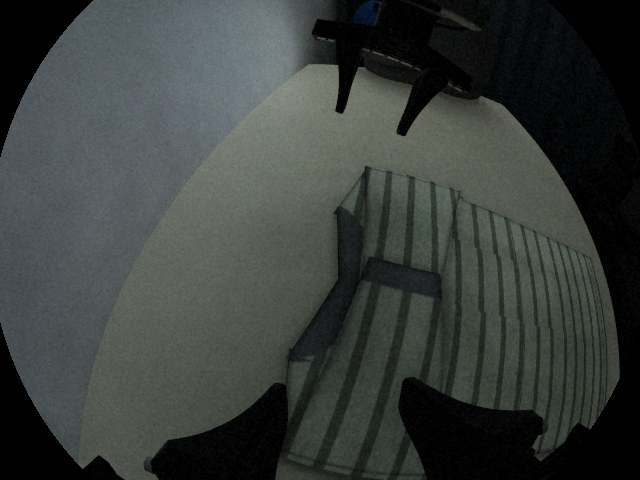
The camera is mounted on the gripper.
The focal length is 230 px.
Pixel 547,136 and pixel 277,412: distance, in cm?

Just about 181.8cm.

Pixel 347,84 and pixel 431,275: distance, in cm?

Just about 18.3cm.

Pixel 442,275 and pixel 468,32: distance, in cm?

Just about 59.9cm.

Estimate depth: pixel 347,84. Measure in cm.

About 17.3cm.

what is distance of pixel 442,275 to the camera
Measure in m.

Somewhere near 0.176m.

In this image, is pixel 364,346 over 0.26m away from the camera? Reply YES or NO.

NO.

